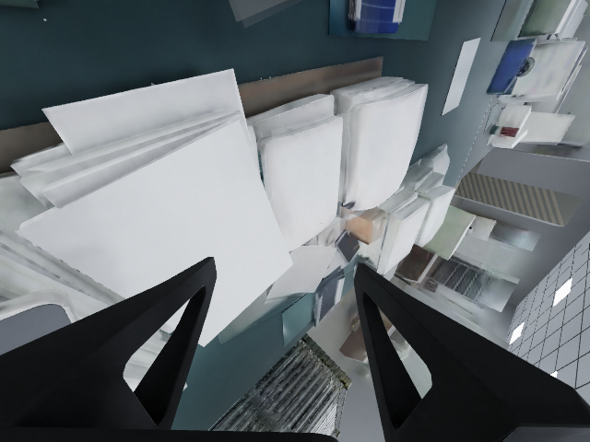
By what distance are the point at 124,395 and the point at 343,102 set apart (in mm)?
461

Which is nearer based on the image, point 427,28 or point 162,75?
point 162,75

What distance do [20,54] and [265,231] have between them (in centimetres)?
27.2

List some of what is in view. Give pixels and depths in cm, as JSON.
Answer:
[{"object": "white slab", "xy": [289, 215], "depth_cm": 39.1}, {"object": "brown cardboard strip", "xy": [254, 103], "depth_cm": 33.8}, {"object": "white sheet", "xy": [116, 232], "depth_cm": 17.2}]

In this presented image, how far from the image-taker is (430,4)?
0.536 metres

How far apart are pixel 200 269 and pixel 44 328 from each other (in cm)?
12.8

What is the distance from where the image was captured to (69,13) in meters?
0.194

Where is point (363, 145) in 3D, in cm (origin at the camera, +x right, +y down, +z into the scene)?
(13.6, -14.9, 43.0)

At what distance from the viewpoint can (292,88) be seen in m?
0.373

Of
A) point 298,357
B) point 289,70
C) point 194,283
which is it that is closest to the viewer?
point 194,283

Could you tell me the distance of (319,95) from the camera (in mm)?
397

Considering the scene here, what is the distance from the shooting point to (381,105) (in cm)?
39.0

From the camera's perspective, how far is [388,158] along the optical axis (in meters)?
0.452

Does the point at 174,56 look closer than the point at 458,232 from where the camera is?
Yes

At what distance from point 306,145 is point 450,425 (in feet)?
1.128

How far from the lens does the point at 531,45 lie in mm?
1067

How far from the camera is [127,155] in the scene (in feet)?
0.601

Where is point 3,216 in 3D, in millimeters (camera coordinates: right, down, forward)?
(-268, -4, 199)
